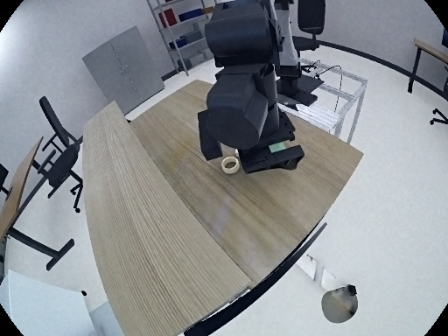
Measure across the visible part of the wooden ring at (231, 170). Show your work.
Real span: about 4.1 cm
Opposite edges: (222, 167), (238, 162)
Span in the image = sqrt((238 - 222)^2 + (167 - 162)^2) = 17 px
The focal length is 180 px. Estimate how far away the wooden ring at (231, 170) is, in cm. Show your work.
Depth = focal length * real span / span in the image = 180 * 4.1 / 17 = 43.4 cm
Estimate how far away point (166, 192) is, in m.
0.261
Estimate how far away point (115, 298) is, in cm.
16.9
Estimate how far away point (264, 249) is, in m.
0.298
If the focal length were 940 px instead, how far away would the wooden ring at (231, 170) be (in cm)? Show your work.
Depth = focal length * real span / span in the image = 940 * 4.1 / 17 = 226.7 cm
